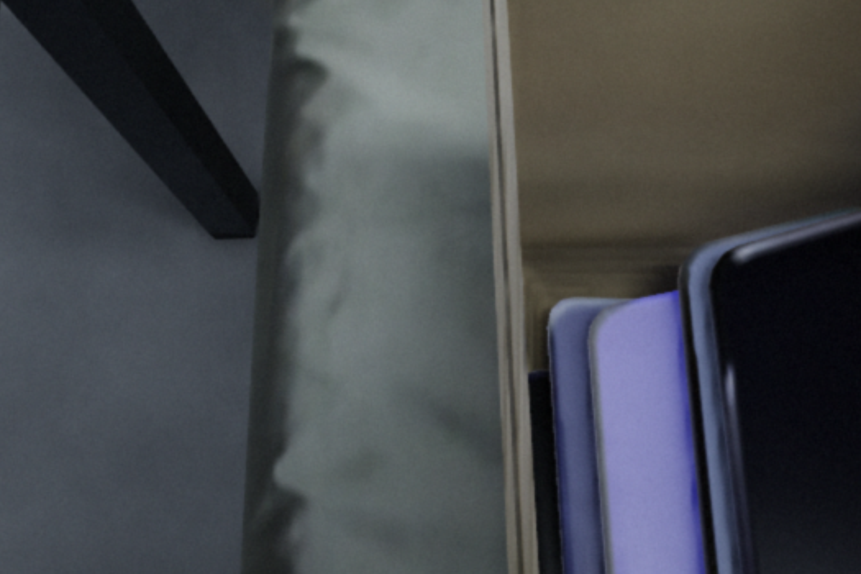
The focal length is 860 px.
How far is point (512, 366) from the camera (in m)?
0.060
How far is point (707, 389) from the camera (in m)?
0.250
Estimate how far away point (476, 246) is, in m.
0.308
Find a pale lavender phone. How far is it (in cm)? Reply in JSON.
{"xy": [671, 538], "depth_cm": 24.8}
